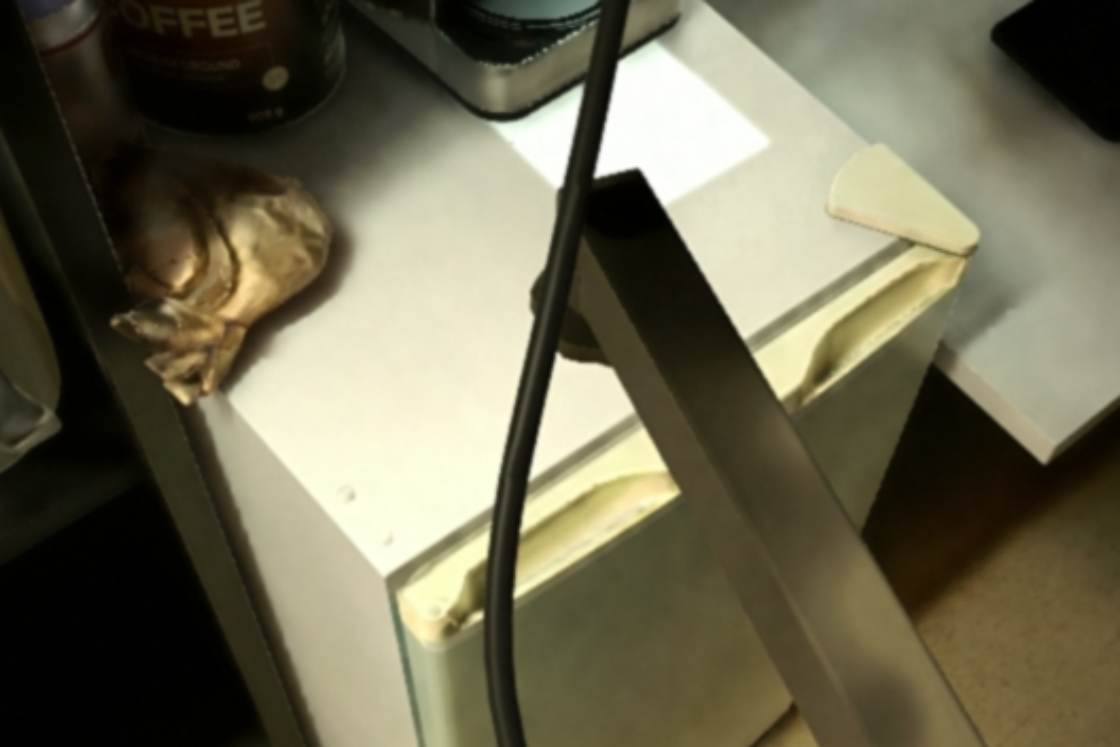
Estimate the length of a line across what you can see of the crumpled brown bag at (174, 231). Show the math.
True span ≈ 13.2 cm
Edge pixels: (97, 161), (265, 313)
Span in the image = sqrt((265 - 97)^2 + (313 - 161)^2) = 227 px
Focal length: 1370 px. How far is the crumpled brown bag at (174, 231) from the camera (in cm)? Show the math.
Depth = focal length * true span / span in the image = 1370 * 13.2 / 227 = 79.7 cm
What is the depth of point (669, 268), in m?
0.283
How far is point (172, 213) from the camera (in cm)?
79.5
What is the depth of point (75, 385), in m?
0.927
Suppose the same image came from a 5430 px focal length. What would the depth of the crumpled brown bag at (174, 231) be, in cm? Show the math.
Depth = focal length * true span / span in the image = 5430 * 13.2 / 227 = 315.8 cm
